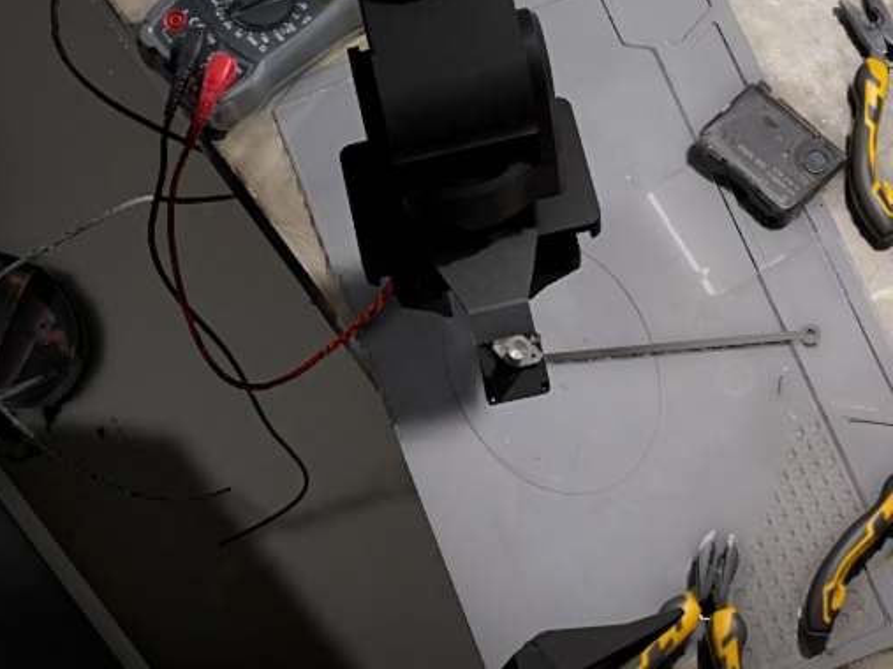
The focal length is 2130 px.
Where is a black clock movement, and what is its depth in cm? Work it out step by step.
Position in the image: (784, 166)
Endpoints: (721, 110), (816, 195)
Span in the image = √((816 - 721)² + (195 - 110)²) = 127 px
Actual span ≈ 6.0 cm
Depth = focal length × actual span / span in the image = 2130 × 6.0 / 127 = 100.6 cm
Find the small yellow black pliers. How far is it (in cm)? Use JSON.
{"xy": [879, 217], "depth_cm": 99.6}
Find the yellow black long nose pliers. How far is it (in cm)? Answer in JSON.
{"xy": [828, 587], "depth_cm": 94.1}
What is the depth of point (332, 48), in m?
1.071
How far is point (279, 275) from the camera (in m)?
1.621
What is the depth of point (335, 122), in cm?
105.7
